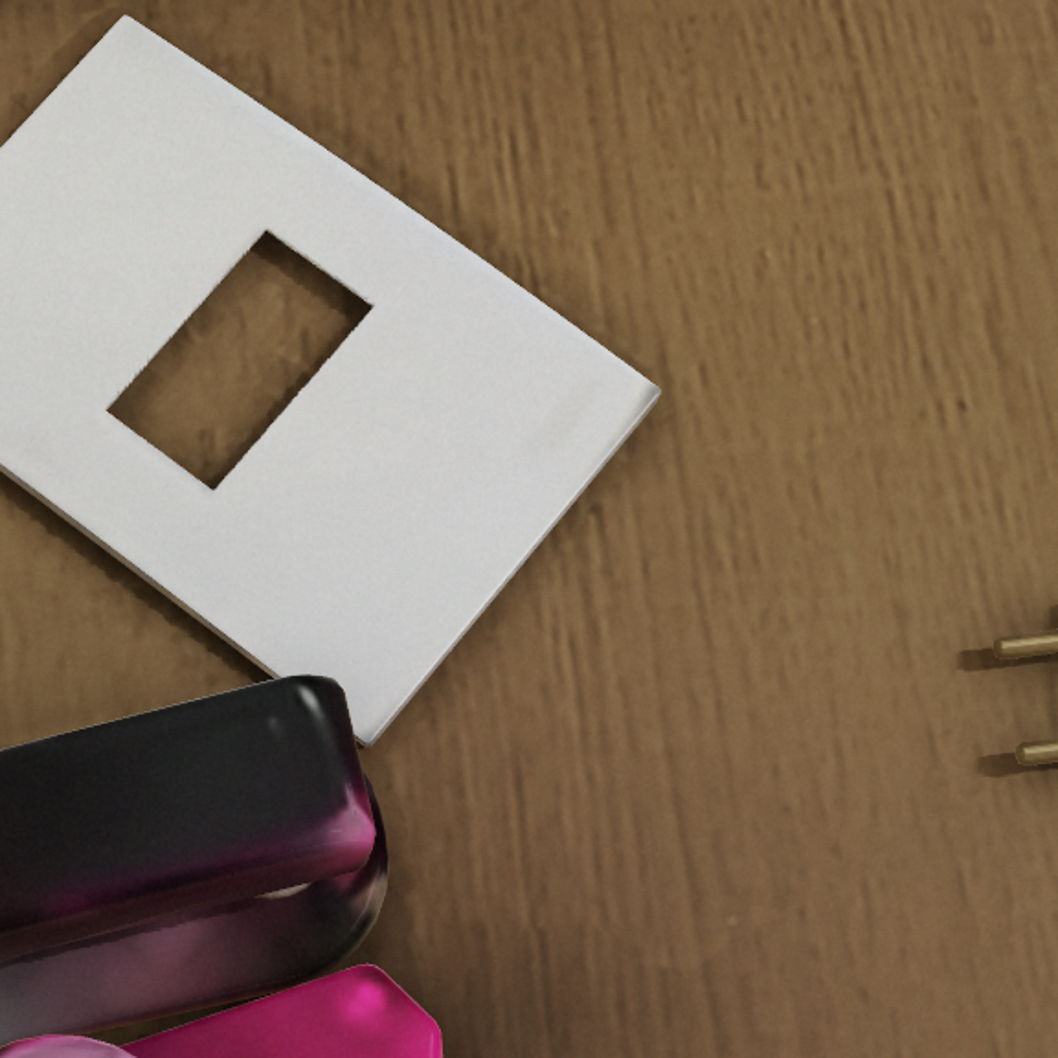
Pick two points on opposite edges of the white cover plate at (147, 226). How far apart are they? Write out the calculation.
Real size ≈ 8.4 cm
Edges: (104, 550), (380, 187)
Size in pixels = √((380 - 104)² + (550 - 187)²) = 456 px
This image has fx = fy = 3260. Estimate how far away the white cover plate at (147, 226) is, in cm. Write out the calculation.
Distance from the camera = focal length · real size / size in pixels = 3260 · 8.4 / 456 = 60.1 cm
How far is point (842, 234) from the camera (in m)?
0.593
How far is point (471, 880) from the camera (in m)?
0.552
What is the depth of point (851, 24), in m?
0.608
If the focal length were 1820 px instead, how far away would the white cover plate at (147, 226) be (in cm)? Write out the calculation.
Distance from the camera = focal length · real size / size in pixels = 1820 · 8.4 / 456 = 33.5 cm
